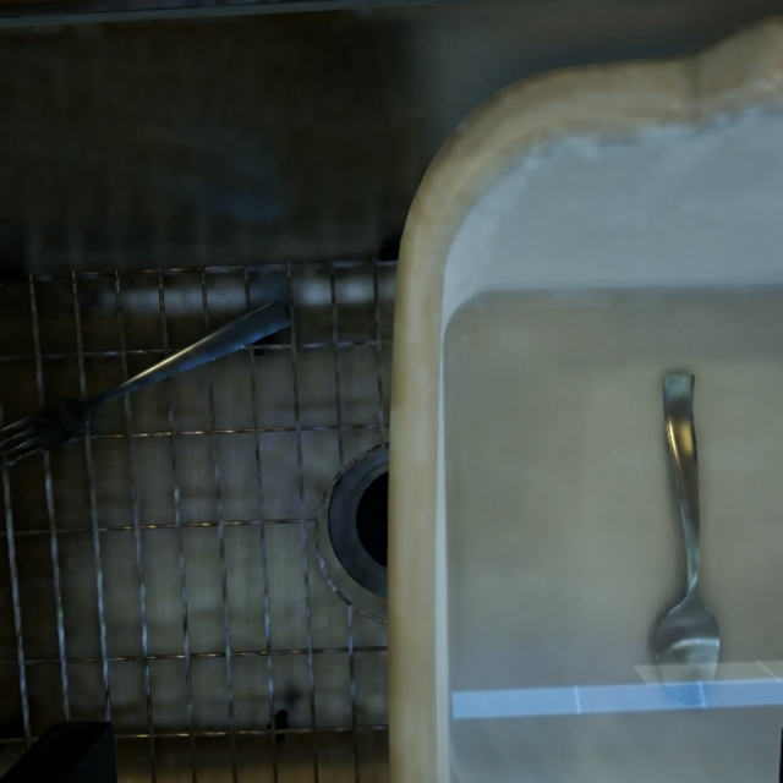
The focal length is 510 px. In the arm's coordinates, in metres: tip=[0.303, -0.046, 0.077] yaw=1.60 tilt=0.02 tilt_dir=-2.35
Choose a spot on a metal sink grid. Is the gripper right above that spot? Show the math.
Metal sink grid: pixel (274, 726)
Spot straight below the gripper: (420, 561)
Offset right in the image ~ -0.086 m
Offset up in the image ~ -0.178 m
Image right, in the arm's axes = (cos(yaw), sin(yaw)) = (cos(1.60), sin(1.60)) = (-0.029, 1.000)
Image up, in the arm's axes = (-sin(yaw), cos(yaw)) = (-1.000, -0.029)
Move = offset right * image right + offset up * image up = -0.086 * (-0.029, 1.000) + (-0.178) * (-1.000, -0.029) = (0.180, -0.081) m
Goal = tip + move = (0.303, -0.046) + (0.180, -0.081) = (0.483, -0.127) m
Length of the move = sqrt(0.180**2 + (-0.081)**2) = 0.197 m
Lined up (within 0.02 m)? 0.197 >= 0.02, so no
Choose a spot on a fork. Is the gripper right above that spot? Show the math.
Fork: pixel (235, 333)
Spot straight below the gripper: (420, 561)
Offset right in the image ~ -0.107 m
Offset up in the image ~ 0.076 m
Image right, in the arm's axes = (cos(yaw), sin(yaw)) = (cos(1.60), sin(1.60)) = (-0.029, 1.000)
Image up, in the arm's axes = (-sin(yaw), cos(yaw)) = (-1.000, -0.029)
Move = offset right * image right + offset up * image up = -0.107 * (-0.029, 1.000) + 0.076 * (-1.000, -0.029) = (-0.073, -0.109) m
Goal = tip + move = (0.303, -0.046) + (-0.073, -0.109) = (0.230, -0.155) m
Length of the move = sqrt((-0.073)**2 + (-0.109)**2) = 0.131 m
Lined up (within 0.02 m)? 0.131 >= 0.02, so no
